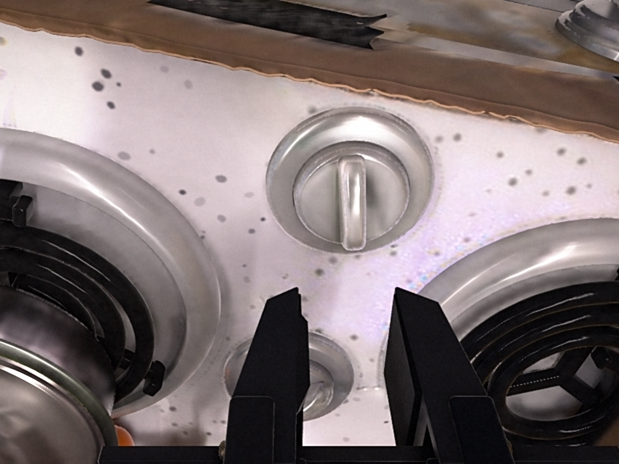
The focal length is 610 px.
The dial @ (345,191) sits 0.169 m from the camera.
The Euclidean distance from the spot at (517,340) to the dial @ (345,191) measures 0.086 m.
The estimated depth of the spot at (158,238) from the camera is 0.186 m.
